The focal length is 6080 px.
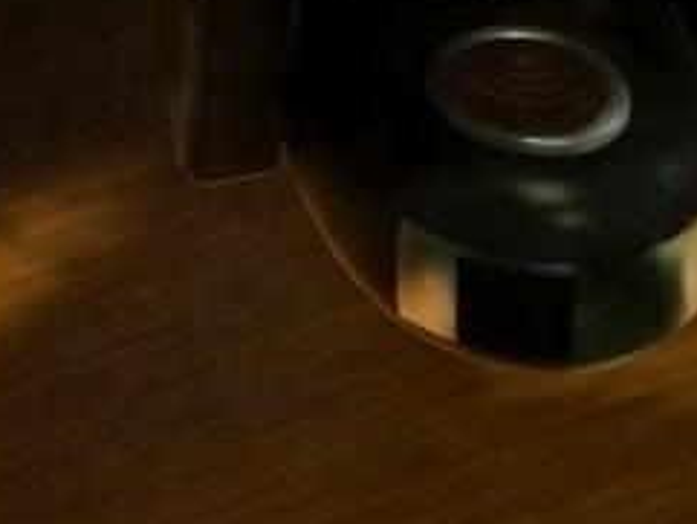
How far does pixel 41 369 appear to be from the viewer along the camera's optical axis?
1.664ft

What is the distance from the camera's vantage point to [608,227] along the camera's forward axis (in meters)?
0.443

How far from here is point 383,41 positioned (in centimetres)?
45.4

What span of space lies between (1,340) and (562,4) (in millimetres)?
75

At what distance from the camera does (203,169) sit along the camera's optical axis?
0.465 meters

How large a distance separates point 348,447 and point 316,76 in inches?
1.98

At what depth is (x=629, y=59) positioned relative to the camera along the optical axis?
45.4 cm

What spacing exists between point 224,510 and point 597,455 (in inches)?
1.21

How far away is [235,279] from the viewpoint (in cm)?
51.7

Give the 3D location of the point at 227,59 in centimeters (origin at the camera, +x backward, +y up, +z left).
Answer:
(-45.3, 1.5, 0.9)

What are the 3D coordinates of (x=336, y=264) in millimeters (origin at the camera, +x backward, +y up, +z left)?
(-518, 0, 1)

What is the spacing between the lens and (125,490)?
1.613ft

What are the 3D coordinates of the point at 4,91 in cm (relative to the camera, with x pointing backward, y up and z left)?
(-54.5, 1.5, 3.1)

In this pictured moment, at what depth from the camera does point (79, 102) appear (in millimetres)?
543

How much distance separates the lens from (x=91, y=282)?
0.518m

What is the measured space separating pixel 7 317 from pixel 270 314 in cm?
2.2
